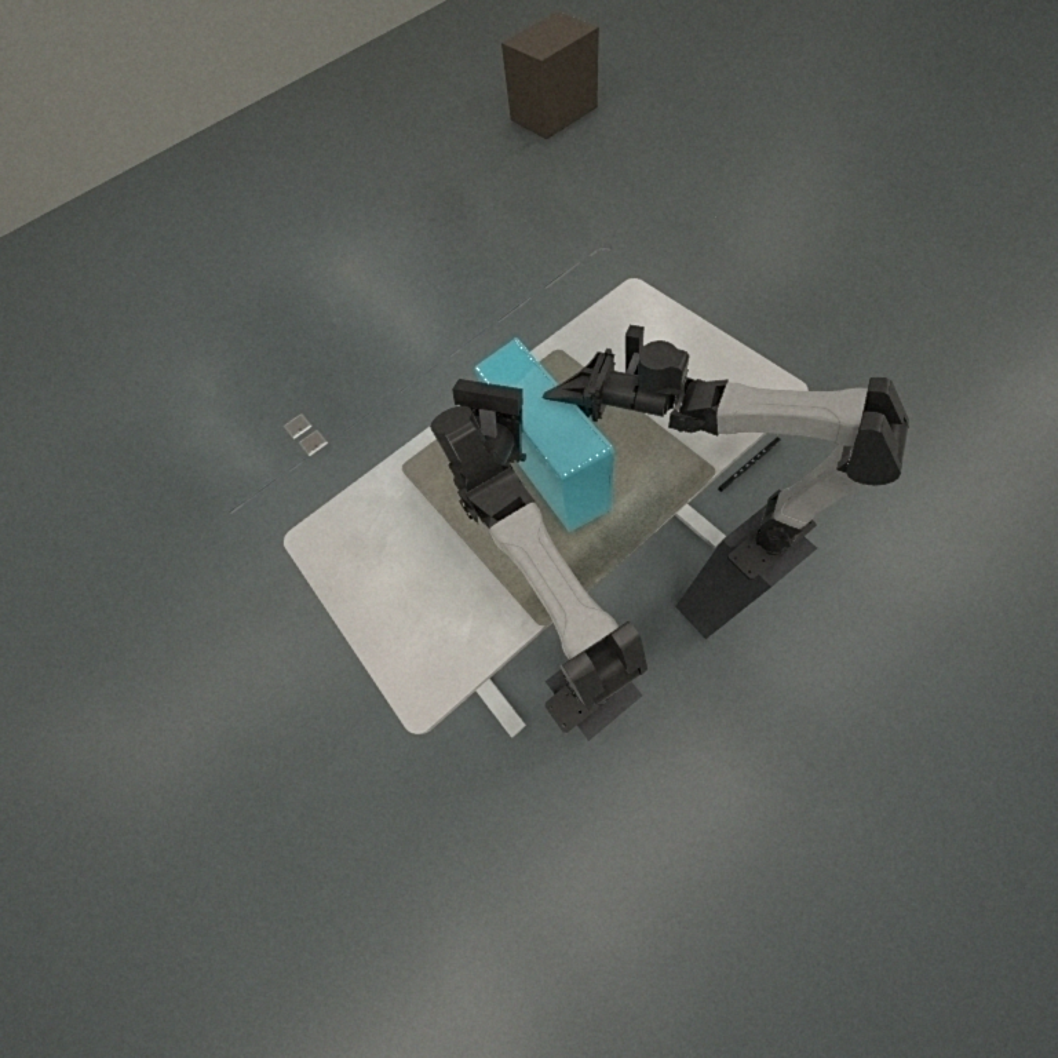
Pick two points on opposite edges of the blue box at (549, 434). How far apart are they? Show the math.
True size ≈ 37.0 cm
Opposite edges: (491, 355), (607, 512)
Size in pixels = sqrt((607 - 491)^2 + (512 - 355)^2) = 195 px
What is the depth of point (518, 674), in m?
1.55
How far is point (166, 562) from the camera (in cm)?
188.2
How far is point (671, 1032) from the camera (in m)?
1.17
